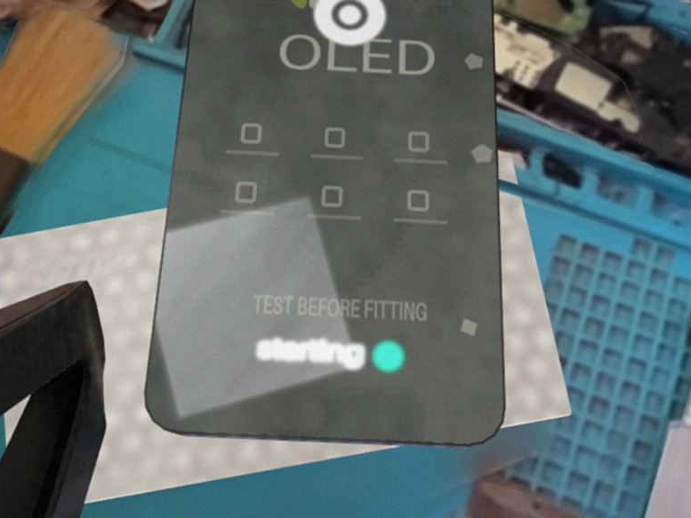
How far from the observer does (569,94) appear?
0.24 m

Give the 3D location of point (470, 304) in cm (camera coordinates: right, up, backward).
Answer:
(2.7, -1.0, -15.0)

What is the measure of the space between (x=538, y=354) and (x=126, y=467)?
135mm

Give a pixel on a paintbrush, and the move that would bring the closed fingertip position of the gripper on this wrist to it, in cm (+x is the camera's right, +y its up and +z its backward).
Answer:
(51, 81), offset (-11.6, 7.3, -14.5)

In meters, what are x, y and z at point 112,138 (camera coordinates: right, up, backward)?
(-0.085, 0.043, -0.253)

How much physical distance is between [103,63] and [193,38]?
0.330ft

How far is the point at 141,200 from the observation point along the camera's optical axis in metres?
0.25

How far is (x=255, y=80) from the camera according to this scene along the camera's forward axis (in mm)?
165

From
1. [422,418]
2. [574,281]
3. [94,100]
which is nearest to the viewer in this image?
[422,418]

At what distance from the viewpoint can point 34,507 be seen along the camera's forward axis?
86 mm

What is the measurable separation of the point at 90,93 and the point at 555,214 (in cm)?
17.0

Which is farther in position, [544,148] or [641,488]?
[544,148]

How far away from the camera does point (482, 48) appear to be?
0.17 metres

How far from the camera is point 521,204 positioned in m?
0.24

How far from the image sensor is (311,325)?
5.80 inches

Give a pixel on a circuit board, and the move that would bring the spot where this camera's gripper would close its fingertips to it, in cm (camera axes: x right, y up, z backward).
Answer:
(585, 92), offset (7.3, 6.8, -14.2)

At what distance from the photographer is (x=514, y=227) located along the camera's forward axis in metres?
0.24

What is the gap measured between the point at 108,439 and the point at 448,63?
15.2 centimetres

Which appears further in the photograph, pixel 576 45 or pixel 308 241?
pixel 576 45

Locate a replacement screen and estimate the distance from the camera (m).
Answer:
(350,289), 0.150 m
